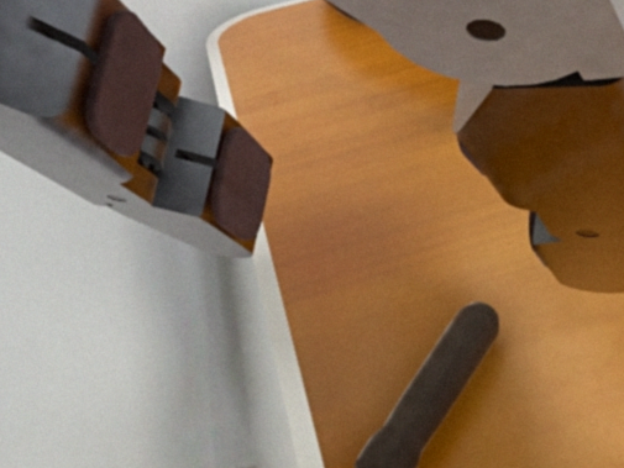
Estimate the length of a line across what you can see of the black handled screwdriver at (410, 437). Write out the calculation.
Actual size: about 1.6 cm
Edge pixels: (385, 421), (424, 447)
Size in pixels = sqrt((424 - 385)^2 + (447 - 421)^2) = 47 px
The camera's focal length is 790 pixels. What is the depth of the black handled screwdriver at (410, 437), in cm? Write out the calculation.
Depth = focal length * actual size / size in pixels = 790 * 1.6 / 47 = 26.9 cm
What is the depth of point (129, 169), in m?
0.18
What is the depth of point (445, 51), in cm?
10.3
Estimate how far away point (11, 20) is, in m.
0.15
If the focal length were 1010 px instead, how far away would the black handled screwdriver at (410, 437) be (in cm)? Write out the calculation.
Depth = focal length * actual size / size in pixels = 1010 * 1.6 / 47 = 34.4 cm
